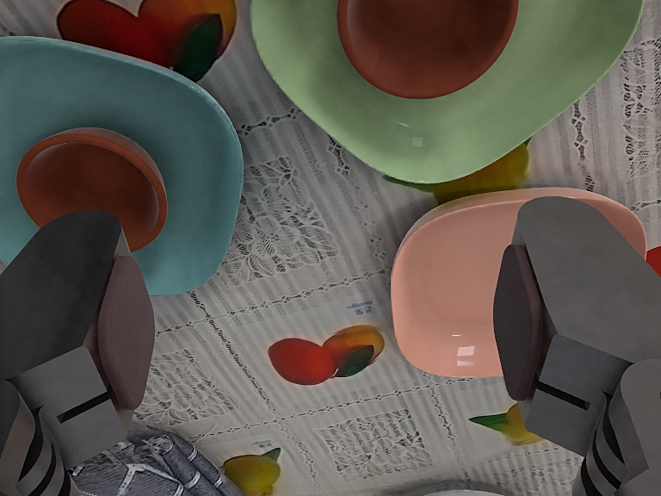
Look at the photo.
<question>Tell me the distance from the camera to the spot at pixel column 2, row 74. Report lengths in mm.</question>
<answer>289</answer>
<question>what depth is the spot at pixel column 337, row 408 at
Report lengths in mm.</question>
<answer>474</answer>
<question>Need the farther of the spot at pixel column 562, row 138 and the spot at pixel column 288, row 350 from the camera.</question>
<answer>spot at pixel column 288, row 350</answer>
